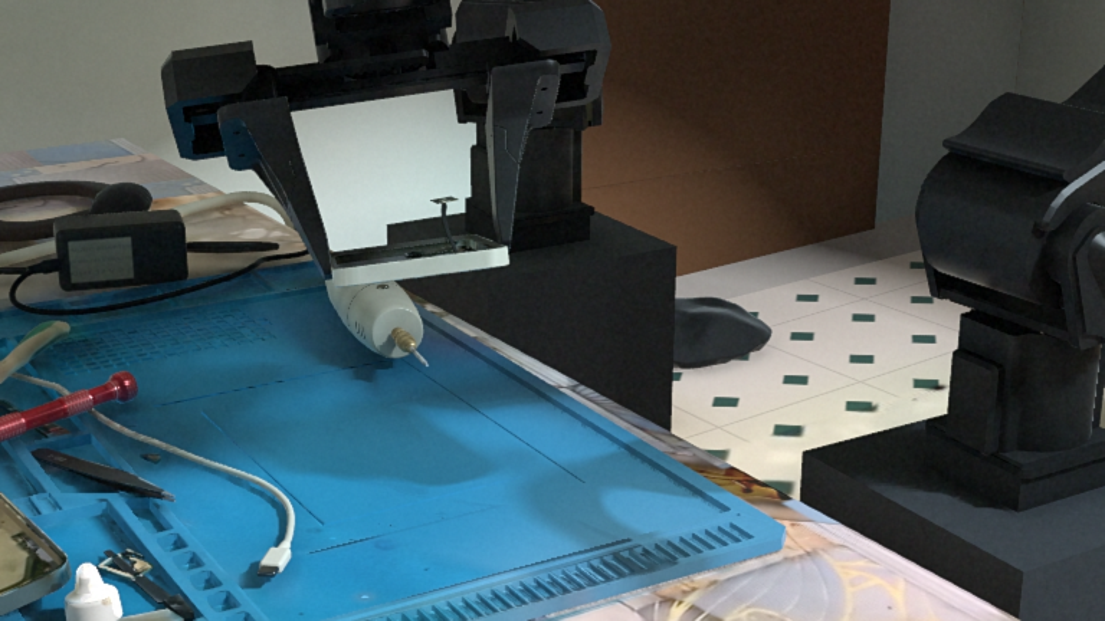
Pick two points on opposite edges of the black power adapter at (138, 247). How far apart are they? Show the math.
Real size ≈ 7.5 cm
Edge pixels: (56, 255), (186, 244)
Size in the image = √((186 − 56)² + (255 − 244)²) = 130 px
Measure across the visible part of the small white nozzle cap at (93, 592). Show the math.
Real size ≈ 1.7 cm
Edge pixels: (70, 592), (117, 592)
Size in the image = 117 − 70 = 47 px
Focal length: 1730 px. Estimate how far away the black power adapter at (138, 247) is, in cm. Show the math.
Depth = focal length × real size / size in the image = 1730 × 7.5 / 130 = 99.8 cm
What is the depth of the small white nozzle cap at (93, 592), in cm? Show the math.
Depth = focal length × real size / size in the image = 1730 × 1.7 / 47 = 62.6 cm
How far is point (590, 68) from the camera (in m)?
0.746
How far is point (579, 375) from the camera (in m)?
1.107
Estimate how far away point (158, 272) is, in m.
1.027
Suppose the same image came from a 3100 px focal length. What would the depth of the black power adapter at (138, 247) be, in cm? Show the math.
Depth = focal length × real size / size in the image = 3100 × 7.5 / 130 = 178.8 cm
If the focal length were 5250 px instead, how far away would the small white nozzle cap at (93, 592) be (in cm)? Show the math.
Depth = focal length × real size / size in the image = 5250 × 1.7 / 47 = 189.9 cm
